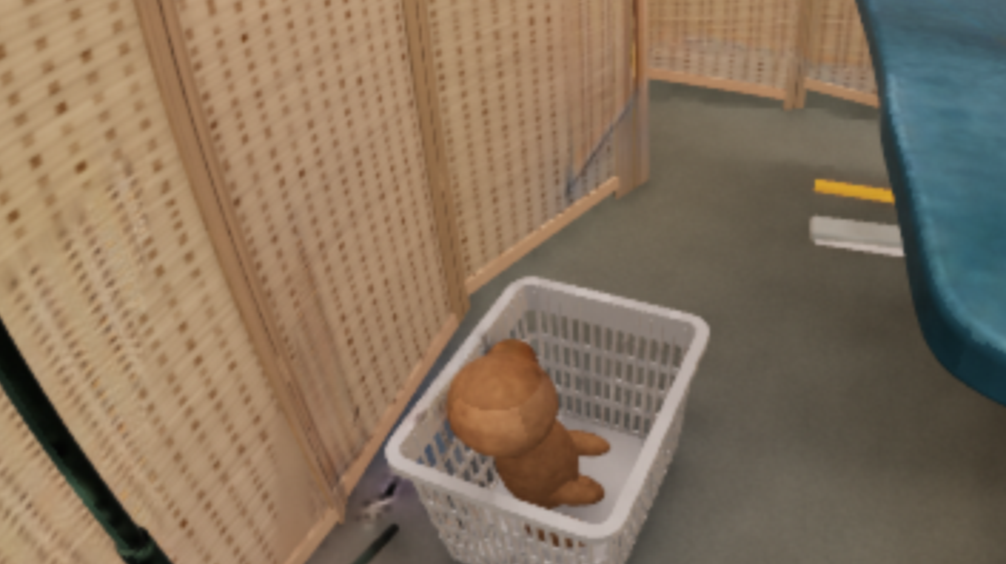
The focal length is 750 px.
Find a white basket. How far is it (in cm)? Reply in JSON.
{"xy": [628, 499], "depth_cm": 78.5}
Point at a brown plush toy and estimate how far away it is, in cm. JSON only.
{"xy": [503, 420], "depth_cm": 73.6}
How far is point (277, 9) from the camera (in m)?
0.741
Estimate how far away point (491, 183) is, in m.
1.343
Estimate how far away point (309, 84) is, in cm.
83.0
